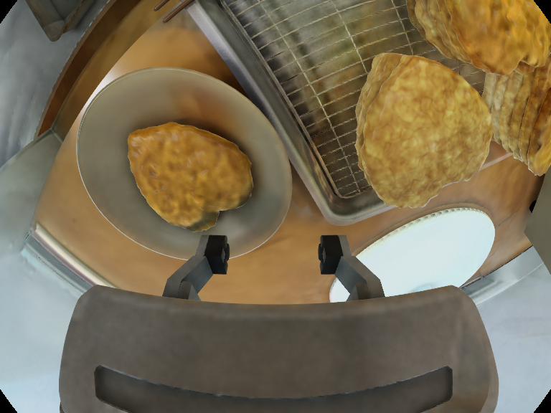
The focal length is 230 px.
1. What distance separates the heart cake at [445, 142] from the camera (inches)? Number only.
5.4
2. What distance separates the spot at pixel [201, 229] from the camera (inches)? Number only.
9.7
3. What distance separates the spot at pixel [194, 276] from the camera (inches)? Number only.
4.3
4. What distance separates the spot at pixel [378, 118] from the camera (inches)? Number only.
5.2
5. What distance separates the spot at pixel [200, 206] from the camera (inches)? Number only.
8.7
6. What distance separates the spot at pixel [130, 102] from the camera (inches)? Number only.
5.9
